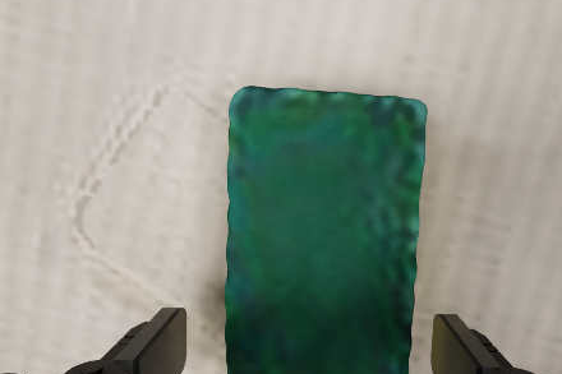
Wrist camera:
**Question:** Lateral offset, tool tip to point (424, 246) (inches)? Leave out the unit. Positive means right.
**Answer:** 1.8

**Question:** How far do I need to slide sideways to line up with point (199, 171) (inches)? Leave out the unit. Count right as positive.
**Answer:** -1.7

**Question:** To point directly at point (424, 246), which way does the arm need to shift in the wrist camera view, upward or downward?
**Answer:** up

